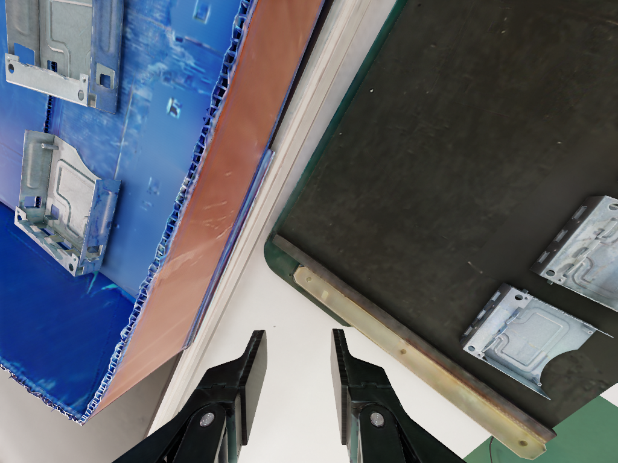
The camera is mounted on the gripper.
Tell me how far into the scene the spot at pixel (x=234, y=445) sits, measured from the camera. Report lengths in centimetres. Answer: 6.8
What is the distance between the camera and the silver metal accessory located at (x=33, y=23) (centimetres)? Answer: 20.7
closer to camera: the spot at pixel (x=587, y=233) or the spot at pixel (x=305, y=63)? Answer: spot at pixel (x=305, y=63)
How far from the camera would you say the spot at pixel (x=423, y=54) is (centimetres)? Answer: 30.1
How far off is the silver metal accessory located at (x=33, y=23) from the spot at pixel (x=234, y=445) (centimetres)? Answer: 38.9
Find the distance between the spot at pixel (x=123, y=164) and the camera. Report lengths in centimetres. Answer: 21.6
Does the spot at pixel (x=247, y=308) lie beyond 30 cm of the camera? Yes or no? Answer: yes
